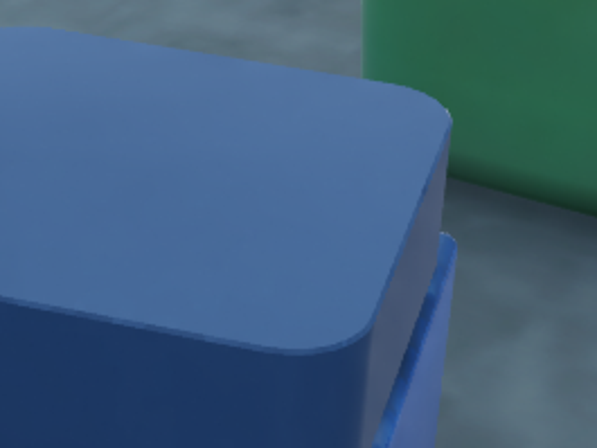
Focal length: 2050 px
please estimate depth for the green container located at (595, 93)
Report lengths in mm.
314 millimeters

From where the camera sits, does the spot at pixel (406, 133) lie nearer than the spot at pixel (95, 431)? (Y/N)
N

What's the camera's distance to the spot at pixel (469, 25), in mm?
318 millimeters

